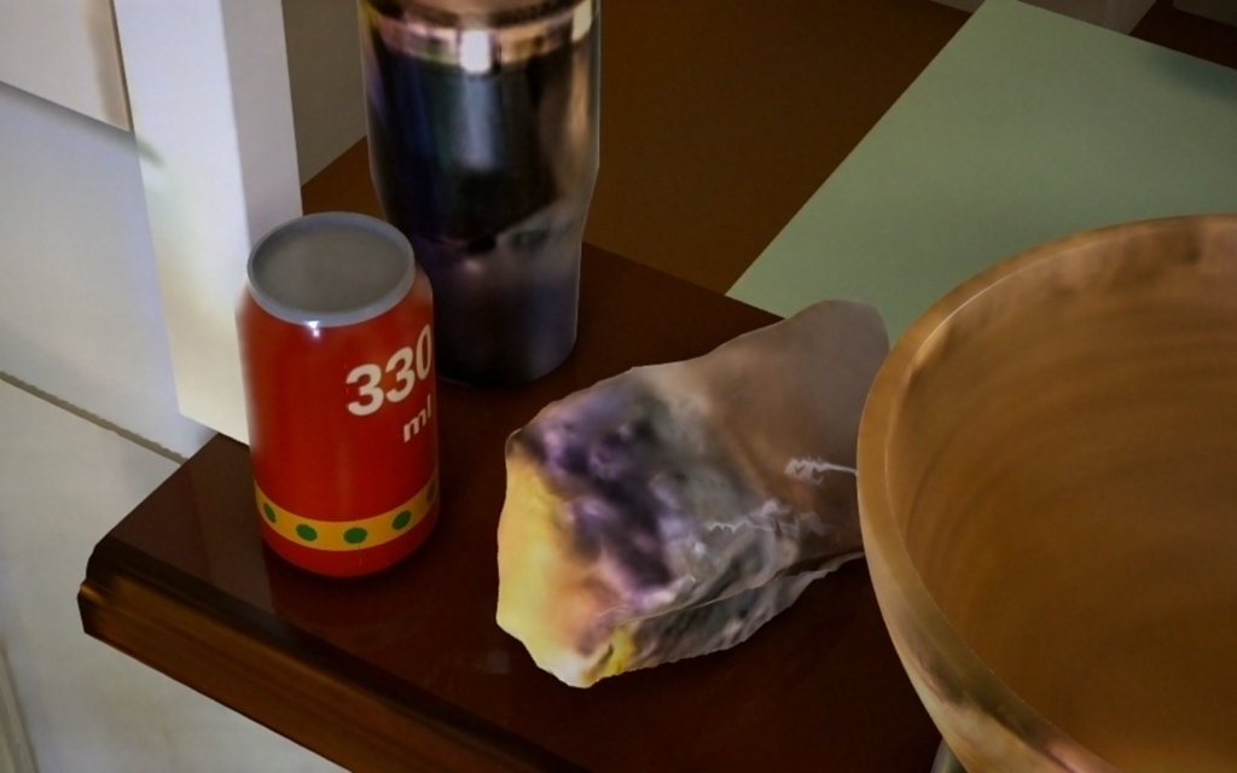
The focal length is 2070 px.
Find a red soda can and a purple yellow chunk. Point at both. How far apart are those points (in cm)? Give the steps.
Red soda can: pixel (341, 445), depth ≈ 69.1 cm
Purple yellow chunk: pixel (718, 546), depth ≈ 67.6 cm
Difference in the image plane ≈ 12.9 cm
Depth difference = 69.1 - 67.6 = 1.5 cm
Total distance = √(difference in the image plane² + depth difference²) = √(12.9² + 1.5²) = 13.0 cm
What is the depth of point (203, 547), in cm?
75.2
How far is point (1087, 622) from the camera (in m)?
0.70
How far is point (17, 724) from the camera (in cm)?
103.8
